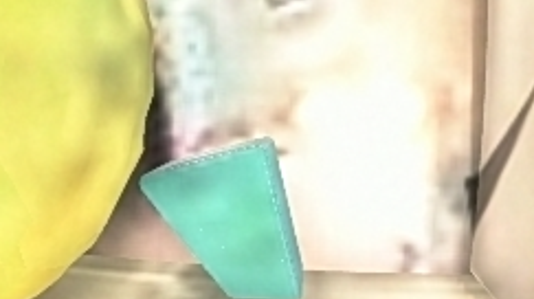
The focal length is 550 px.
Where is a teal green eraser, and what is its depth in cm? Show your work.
Pixel: (209, 196)
Endpoints: (204, 153), (240, 298)
Apparent size = √((240 - 204)² + (298 - 153)²) = 149 px
Physical size ≈ 1.6 cm
Distance from the camera = focal length × physical size / apparent size = 550 × 1.6 / 149 = 5.9 cm
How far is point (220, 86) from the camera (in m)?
0.068
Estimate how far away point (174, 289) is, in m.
0.062
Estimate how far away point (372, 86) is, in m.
0.068
